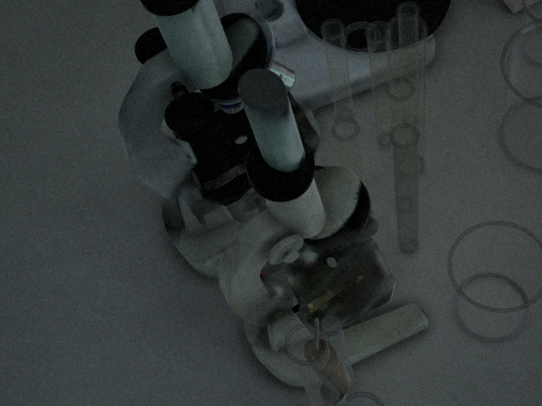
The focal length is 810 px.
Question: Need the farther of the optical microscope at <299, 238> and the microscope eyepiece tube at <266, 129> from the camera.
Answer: the optical microscope

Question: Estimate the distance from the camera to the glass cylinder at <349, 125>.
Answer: 54.3 cm

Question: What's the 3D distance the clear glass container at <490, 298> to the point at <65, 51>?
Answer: 47.0 cm

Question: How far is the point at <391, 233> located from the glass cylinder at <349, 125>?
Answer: 13.9 cm

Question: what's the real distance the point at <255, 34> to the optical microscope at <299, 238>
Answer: 13.7 cm

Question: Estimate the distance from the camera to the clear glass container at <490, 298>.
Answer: 61.0 cm

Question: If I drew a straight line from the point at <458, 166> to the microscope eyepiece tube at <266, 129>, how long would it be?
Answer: 31.8 cm

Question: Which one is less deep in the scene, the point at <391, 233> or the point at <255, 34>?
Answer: the point at <255, 34>

